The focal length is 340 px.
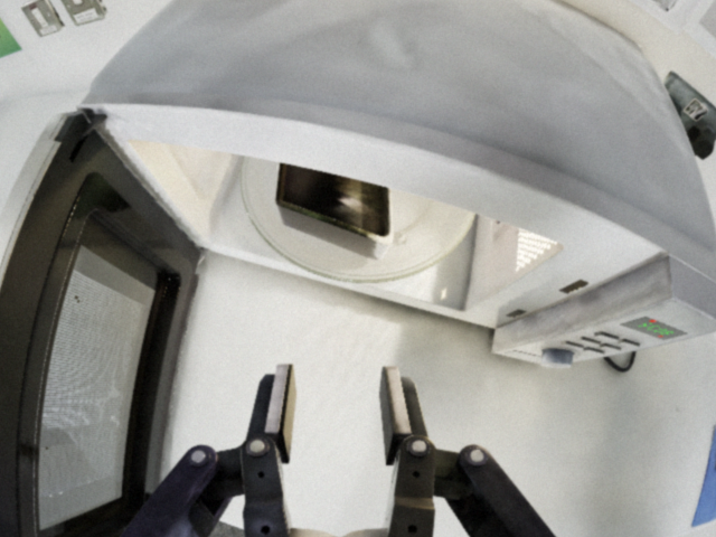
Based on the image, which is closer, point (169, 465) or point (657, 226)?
point (657, 226)

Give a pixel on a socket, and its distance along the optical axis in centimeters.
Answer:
(689,122), 27.0 centimeters

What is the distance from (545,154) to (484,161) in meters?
0.035

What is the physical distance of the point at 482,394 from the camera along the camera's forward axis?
346 mm

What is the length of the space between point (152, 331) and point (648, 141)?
443 mm

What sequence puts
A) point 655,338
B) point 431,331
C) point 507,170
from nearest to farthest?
point 507,170 → point 655,338 → point 431,331

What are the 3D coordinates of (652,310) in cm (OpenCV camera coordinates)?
(17.0, 2.2, 14.3)

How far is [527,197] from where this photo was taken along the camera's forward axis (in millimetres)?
142

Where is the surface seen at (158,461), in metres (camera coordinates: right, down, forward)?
(-0.208, 0.203, 0.273)

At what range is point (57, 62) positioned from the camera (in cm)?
39.2

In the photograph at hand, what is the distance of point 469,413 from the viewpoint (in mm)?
338

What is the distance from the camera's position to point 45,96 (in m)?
0.473

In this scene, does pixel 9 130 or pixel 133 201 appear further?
pixel 9 130

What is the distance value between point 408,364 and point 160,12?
397 mm

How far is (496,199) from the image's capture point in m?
0.152

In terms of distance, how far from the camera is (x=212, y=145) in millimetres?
167

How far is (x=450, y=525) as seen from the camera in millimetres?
294

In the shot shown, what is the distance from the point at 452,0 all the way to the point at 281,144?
17.4 centimetres
